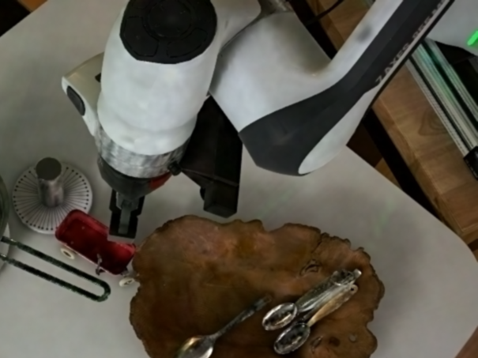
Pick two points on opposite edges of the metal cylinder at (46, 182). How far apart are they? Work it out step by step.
Real size ≈ 3.2 cm
Endpoints: (37, 183), (63, 181)
Size in pixels = √((63 − 37)² + (183 − 181)²) = 26 px
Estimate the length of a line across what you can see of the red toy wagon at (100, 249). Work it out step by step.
Real size ≈ 9.7 cm
Endpoints: (60, 224), (126, 266)
Size in pixels = √((126 − 60)² + (266 − 224)²) = 78 px
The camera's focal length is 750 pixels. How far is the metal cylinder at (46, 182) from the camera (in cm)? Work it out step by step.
Depth = focal length × real size / size in pixels = 750 × 3.2 / 26 = 92.3 cm
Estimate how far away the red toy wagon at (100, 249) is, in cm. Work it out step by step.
Depth = focal length × real size / size in pixels = 750 × 9.7 / 78 = 93.3 cm
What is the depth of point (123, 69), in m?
0.55
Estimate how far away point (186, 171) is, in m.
0.70
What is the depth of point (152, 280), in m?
0.91
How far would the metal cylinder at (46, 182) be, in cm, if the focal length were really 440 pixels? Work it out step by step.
Depth = focal length × real size / size in pixels = 440 × 3.2 / 26 = 54.2 cm
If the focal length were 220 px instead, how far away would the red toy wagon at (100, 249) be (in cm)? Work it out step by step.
Depth = focal length × real size / size in pixels = 220 × 9.7 / 78 = 27.4 cm
